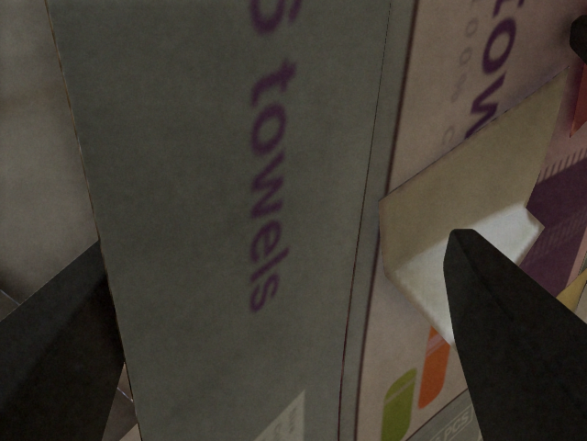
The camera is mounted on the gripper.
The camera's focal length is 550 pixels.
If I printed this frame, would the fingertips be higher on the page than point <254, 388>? yes
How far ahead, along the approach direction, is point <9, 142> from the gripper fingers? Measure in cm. 2.3 centimetres
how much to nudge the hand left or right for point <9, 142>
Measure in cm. 6.1 centimetres to the left
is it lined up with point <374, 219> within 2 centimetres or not no
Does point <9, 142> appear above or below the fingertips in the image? above
